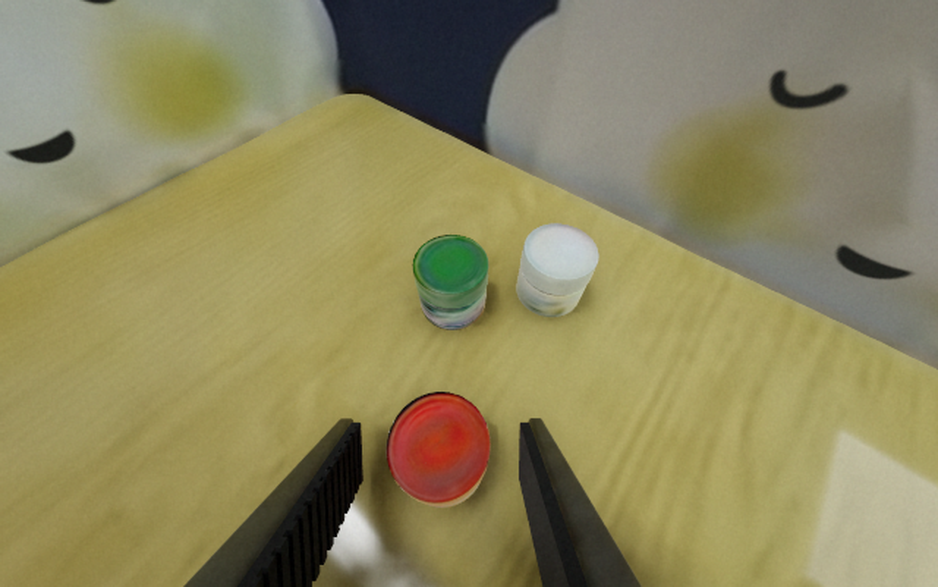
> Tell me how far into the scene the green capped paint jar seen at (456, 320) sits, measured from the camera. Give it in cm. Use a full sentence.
The distance from the camera to the green capped paint jar seen at (456, 320) is 16.2 centimeters.
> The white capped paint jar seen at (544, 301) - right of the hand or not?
Yes
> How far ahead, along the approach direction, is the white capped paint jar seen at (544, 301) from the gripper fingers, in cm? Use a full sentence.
The white capped paint jar seen at (544, 301) lies ahead of the gripper tips, along the gripper axis, by 5.0 centimeters.
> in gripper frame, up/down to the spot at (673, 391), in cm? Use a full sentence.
According to the wrist camera, the spot at (673, 391) sits relative to the claw's center line at 0.4 centimeters up.
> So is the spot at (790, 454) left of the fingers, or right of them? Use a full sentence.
Relative to my fingers, the spot at (790, 454) is on my right.
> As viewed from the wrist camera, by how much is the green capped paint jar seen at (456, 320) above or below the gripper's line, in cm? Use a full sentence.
The TCP, moving up or down in the tool frame to center on the green capped paint jar seen at (456, 320), needs to go 3.4 centimeters up.
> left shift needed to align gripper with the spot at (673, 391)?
No
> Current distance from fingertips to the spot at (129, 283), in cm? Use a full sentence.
Measured from the fingertips, the spot at (129, 283) is 19.2 centimeters away.
